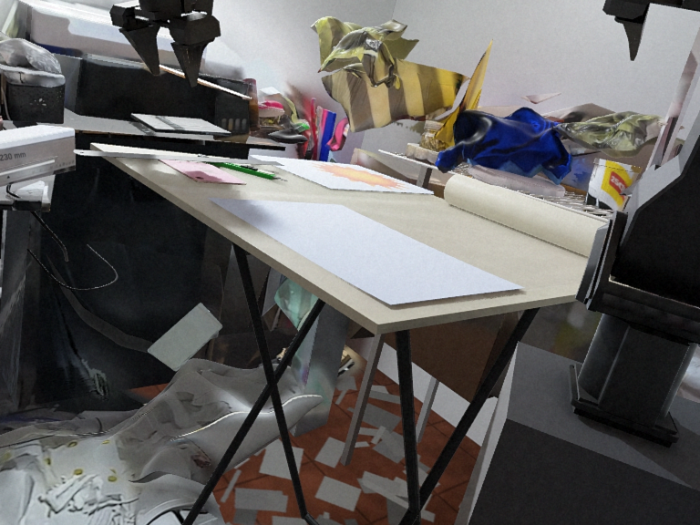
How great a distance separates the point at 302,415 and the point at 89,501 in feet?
1.777

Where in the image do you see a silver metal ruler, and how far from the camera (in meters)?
(178, 159), 0.842 meters

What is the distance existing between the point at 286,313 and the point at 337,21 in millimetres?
689

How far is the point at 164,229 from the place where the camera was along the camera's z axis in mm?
1570

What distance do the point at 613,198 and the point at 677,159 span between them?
2.468ft

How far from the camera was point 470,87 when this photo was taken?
1.087 meters

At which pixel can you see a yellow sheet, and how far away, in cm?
[472,95], 114.3 cm

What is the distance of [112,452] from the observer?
50.18 inches

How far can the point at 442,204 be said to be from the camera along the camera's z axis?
3.480 feet

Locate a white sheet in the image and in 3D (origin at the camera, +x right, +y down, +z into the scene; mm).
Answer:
(387,269), at (37, 7, 564)

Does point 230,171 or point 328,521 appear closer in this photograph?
point 230,171

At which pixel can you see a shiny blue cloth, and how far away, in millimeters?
(508, 136), 1115 millimeters

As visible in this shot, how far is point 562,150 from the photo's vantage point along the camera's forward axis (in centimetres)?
112.8

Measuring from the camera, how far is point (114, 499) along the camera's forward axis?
48.00 inches

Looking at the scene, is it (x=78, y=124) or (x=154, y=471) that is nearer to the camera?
(x=154, y=471)

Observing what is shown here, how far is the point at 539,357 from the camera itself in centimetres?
44.6

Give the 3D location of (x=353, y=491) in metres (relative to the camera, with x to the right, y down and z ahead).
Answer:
(0.008, 0.598, 1.489)

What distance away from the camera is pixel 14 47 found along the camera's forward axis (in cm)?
110.0

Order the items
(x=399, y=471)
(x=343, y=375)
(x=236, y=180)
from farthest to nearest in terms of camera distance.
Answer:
(x=343, y=375) → (x=399, y=471) → (x=236, y=180)

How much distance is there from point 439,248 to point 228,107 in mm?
888

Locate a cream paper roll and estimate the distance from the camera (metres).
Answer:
(512, 213), 0.965 metres

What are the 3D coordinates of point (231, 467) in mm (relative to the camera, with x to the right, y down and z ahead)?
(-260, 451, 1259)
